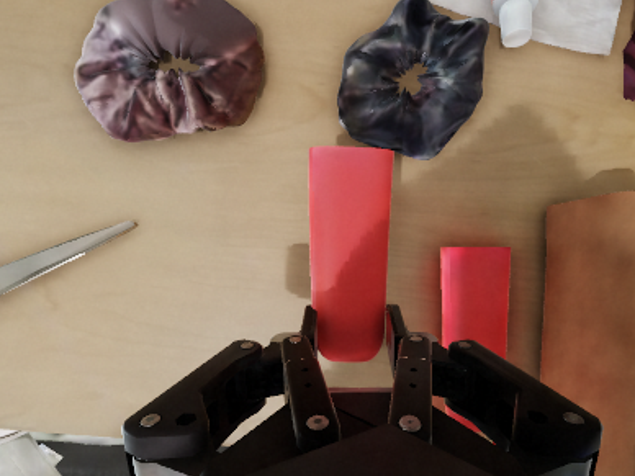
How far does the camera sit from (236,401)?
0.15 metres

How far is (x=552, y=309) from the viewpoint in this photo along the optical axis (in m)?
0.23

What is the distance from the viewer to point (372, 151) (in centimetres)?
19.1

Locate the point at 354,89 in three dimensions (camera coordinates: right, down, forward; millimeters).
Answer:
(24, -87, 244)

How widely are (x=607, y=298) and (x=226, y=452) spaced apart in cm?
21.0

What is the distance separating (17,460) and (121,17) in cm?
65.8

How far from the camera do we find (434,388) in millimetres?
150

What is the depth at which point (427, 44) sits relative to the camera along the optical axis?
241mm

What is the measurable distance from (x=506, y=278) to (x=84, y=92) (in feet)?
0.92

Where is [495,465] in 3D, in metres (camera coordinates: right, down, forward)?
(0.046, 0.059, 0.094)

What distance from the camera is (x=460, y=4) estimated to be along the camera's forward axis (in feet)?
0.85

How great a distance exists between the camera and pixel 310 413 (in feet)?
0.35

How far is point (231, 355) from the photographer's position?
0.15 metres

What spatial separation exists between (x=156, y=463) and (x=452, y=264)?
0.598ft
